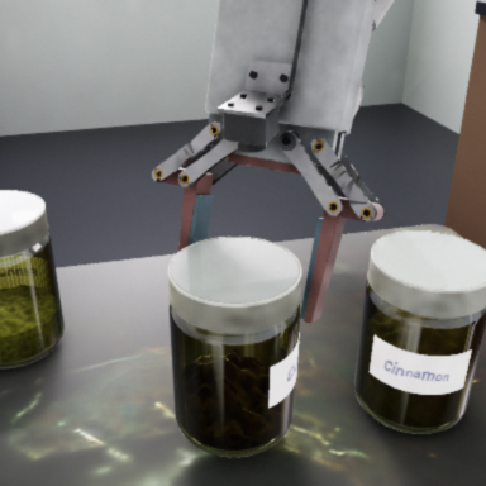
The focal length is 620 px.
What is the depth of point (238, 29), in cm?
35.1
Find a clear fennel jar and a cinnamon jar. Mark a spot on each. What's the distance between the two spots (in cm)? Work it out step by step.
Clear fennel jar: pixel (3, 311), depth ≈ 43.5 cm
Cinnamon jar: pixel (404, 379), depth ≈ 38.5 cm
Gap across the image ≈ 27.0 cm
Depth gap = 43.5 - 38.5 = 5.0 cm
Straight-line distance = sqrt(gap across the image^2 + depth gap^2) = sqrt(27.0^2 + 5.0^2) = 27.5 cm
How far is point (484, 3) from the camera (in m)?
1.779
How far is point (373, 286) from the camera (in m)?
0.384
